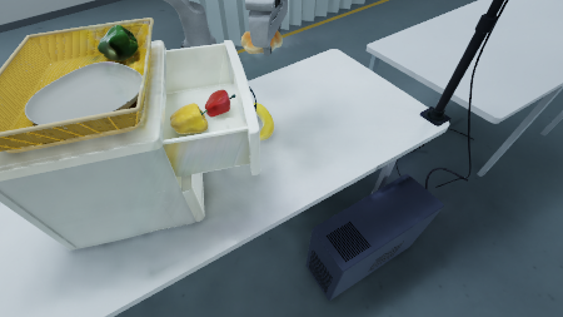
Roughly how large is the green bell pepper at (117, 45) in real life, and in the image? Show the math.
Physical size ≈ 8.8 cm
Edge pixels: (106, 57), (131, 32)
Size in the image = √((131 - 106)² + (57 - 32)²) = 35 px
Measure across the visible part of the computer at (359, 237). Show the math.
Physical size ≈ 60.2 cm
Edge pixels: (310, 271), (428, 191)
Size in the image = √((428 - 310)² + (271 - 191)²) = 143 px
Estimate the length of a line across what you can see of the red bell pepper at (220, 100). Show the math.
Physical size ≈ 8.0 cm
Edge pixels: (213, 116), (225, 90)
Size in the image = √((225 - 213)² + (116 - 90)²) = 29 px
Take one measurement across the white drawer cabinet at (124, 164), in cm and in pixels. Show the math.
Physical size ≈ 58.4 cm
Edge pixels: (32, 224), (248, 84)
Size in the image = √((248 - 32)² + (224 - 84)²) = 257 px
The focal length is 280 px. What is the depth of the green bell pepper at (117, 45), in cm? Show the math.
Depth = focal length · physical size / size in the image = 280 · 8.8 / 35 = 70.4 cm
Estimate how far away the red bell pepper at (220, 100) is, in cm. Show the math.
Depth = focal length · physical size / size in the image = 280 · 8.0 / 29 = 77.2 cm
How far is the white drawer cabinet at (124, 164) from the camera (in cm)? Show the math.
Depth = focal length · physical size / size in the image = 280 · 58.4 / 257 = 63.6 cm
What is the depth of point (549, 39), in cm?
118.0
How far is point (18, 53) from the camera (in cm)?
66.3
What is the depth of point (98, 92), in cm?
61.0
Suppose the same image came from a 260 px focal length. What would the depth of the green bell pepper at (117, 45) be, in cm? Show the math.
Depth = focal length · physical size / size in the image = 260 · 8.8 / 35 = 65.4 cm
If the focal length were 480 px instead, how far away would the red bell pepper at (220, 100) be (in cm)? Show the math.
Depth = focal length · physical size / size in the image = 480 · 8.0 / 29 = 132.4 cm
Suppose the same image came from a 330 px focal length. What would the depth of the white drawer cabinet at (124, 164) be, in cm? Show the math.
Depth = focal length · physical size / size in the image = 330 · 58.4 / 257 = 75.0 cm
